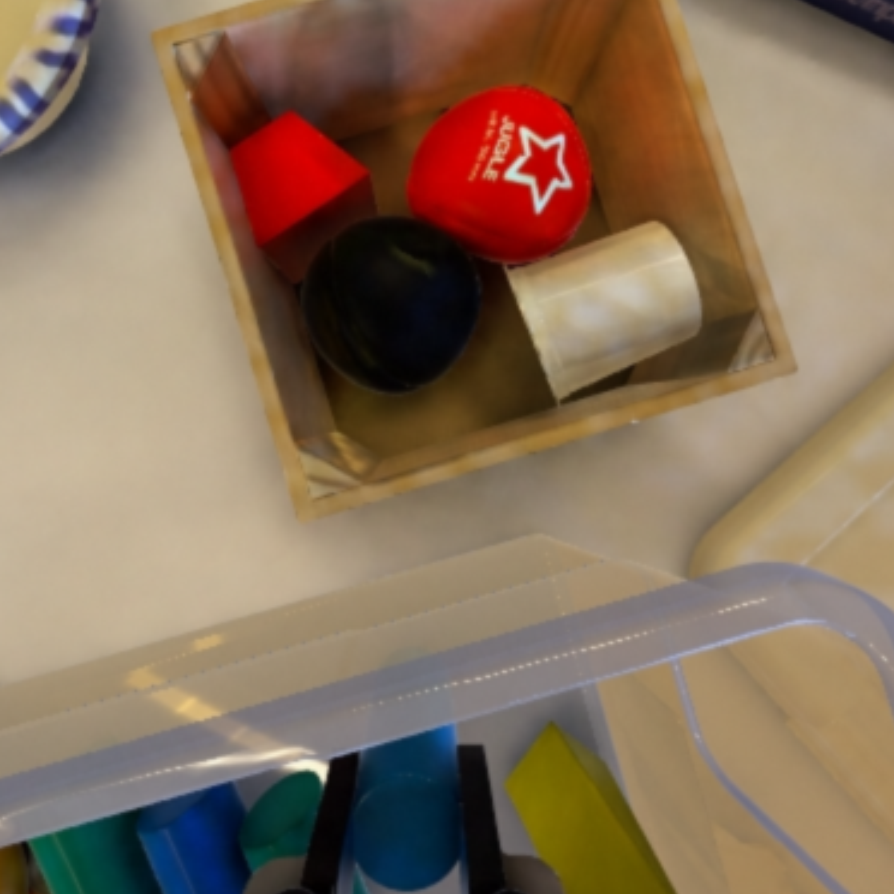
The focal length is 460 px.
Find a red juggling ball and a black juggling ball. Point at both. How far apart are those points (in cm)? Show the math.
Red juggling ball: at (486, 159), depth ≈ 12.6 cm
Black juggling ball: at (378, 323), depth ≈ 12.5 cm
Offset across the image ≈ 5.4 cm
Depth offset = 12.6 - 12.5 = 0.1 cm
Total distance = sqrt(offset across the image^2 + depth offset^2) = sqrt(5.4^2 + 0.1^2) = 5.4 cm
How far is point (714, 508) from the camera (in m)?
0.177
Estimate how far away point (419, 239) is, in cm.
12.9
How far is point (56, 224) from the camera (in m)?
0.179
